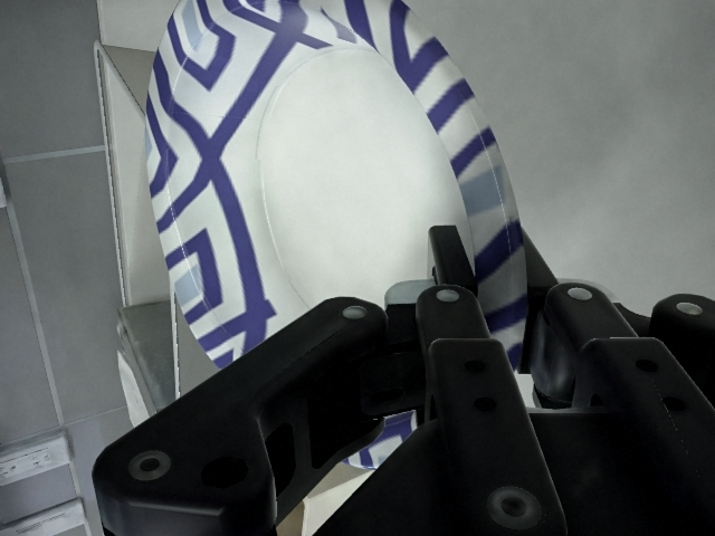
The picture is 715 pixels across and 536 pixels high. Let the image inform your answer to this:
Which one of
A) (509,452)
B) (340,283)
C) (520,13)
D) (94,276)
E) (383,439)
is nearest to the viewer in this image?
(509,452)

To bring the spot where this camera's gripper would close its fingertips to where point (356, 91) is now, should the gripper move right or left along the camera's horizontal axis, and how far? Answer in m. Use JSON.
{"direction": "left", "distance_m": 0.030}

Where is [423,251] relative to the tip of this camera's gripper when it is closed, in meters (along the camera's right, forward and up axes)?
(-0.010, 0.022, 0.003)

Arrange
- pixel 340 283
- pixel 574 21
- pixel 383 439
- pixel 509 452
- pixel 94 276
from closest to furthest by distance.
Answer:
pixel 509 452 → pixel 383 439 → pixel 340 283 → pixel 574 21 → pixel 94 276

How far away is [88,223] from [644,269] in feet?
1.874

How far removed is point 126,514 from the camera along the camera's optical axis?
0.264 feet

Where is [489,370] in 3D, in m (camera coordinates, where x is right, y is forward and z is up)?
(0.019, 0.095, -0.015)

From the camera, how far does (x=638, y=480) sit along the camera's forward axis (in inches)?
3.30

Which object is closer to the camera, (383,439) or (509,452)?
(509,452)

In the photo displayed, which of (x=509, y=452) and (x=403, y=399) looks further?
(x=403, y=399)

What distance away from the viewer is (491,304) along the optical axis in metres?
0.140

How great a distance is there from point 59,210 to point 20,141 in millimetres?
85

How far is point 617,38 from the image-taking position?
0.250m

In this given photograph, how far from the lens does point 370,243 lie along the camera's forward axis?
0.208 metres

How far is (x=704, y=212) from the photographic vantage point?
0.235 metres

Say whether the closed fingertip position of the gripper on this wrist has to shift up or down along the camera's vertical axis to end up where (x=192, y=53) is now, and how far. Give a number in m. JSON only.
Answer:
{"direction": "up", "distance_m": 0.062}

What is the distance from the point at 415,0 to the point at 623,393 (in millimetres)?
307

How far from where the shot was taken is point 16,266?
2.177ft

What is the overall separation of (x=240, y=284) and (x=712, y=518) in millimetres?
187

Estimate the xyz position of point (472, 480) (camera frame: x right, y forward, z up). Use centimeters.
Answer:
(1.3, 7.5, -2.5)

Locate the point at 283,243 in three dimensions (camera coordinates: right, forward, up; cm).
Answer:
(-2.8, 24.1, 0.9)

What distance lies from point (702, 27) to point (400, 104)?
4.64 inches

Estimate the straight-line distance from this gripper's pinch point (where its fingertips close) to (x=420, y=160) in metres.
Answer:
0.034

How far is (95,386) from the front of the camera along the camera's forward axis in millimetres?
833

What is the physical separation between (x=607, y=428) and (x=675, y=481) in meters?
0.017

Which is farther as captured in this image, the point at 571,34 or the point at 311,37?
the point at 571,34

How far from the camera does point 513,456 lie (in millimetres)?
79
